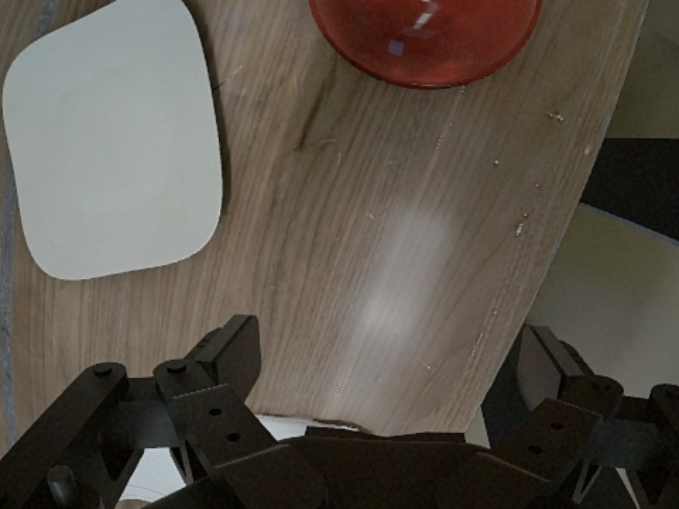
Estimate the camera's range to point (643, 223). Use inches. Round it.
22
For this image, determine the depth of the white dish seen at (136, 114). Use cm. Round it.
33
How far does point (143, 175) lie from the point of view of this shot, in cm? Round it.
34
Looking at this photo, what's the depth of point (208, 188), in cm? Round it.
32
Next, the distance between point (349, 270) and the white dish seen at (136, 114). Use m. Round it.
0.21
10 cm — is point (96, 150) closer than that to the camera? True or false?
False
